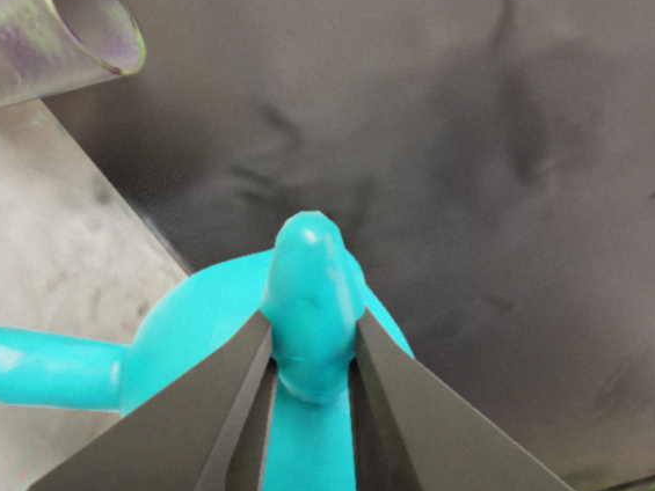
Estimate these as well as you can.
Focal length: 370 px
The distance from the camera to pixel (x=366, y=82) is 280 mm.
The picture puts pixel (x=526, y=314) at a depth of 469 mm.
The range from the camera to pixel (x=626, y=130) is 334 mm.
